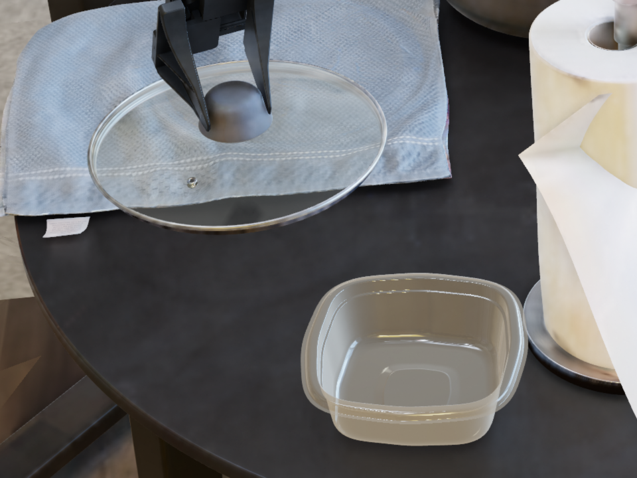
1. Please compute the straight-line distance between the clear plastic container located at 453,370 and the lid located at 308,150. Answer in meters. Leave out the unit.
0.25
2. Please compute the straight-line distance between the white paper towel roll located at 616,294 and the spot at 507,424. Answer in meters. Leave out the unit.
0.16
3. Please compute the straight-line distance between the spot at 138,17 and the spot at 67,145. Answer in meters. Leave out the unit.
0.23
